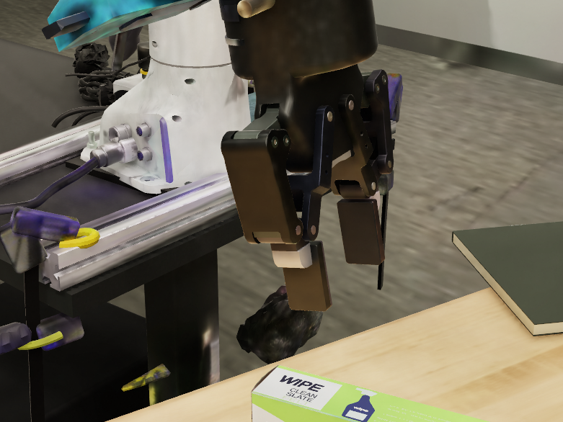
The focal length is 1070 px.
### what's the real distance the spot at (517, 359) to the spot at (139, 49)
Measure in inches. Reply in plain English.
Looks like 35.8 inches.

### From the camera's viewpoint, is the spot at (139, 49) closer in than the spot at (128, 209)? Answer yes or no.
no

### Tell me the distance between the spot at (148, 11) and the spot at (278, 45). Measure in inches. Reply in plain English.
The distance is about 2.9 inches.

